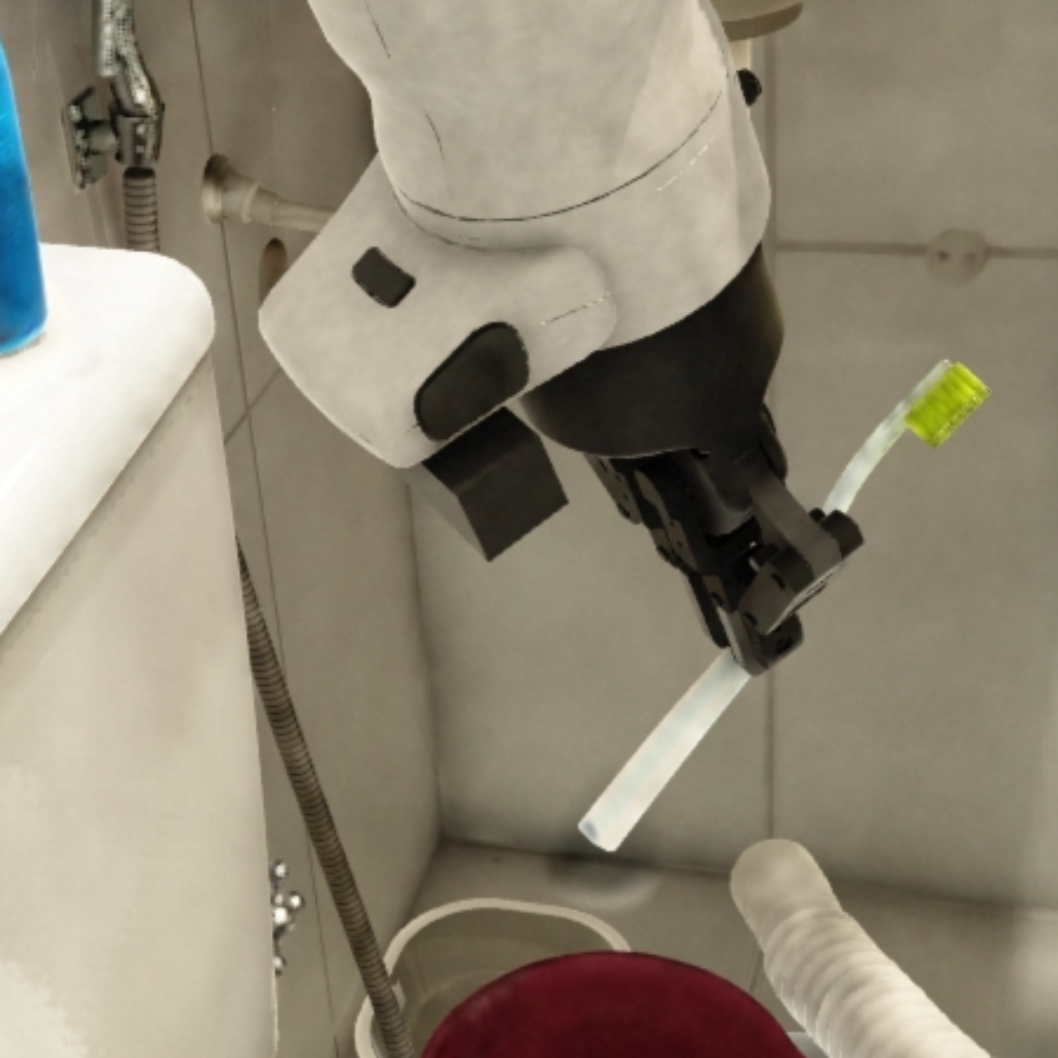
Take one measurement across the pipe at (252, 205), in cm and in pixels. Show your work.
Actual size: about 5.8 cm
Endpoints: (202, 181), (304, 230)
Apparent size = sqrt((304 - 202)^2 + (230 - 181)^2) = 113 px
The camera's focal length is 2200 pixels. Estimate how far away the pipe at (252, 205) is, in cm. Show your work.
Distance from the camera = focal length * actual size / apparent size = 2200 * 5.8 / 113 = 112.9 cm
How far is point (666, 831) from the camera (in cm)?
157.3
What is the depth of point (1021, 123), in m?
1.258
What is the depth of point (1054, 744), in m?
1.442
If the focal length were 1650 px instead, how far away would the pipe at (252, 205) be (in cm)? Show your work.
Distance from the camera = focal length * actual size / apparent size = 1650 * 5.8 / 113 = 84.7 cm
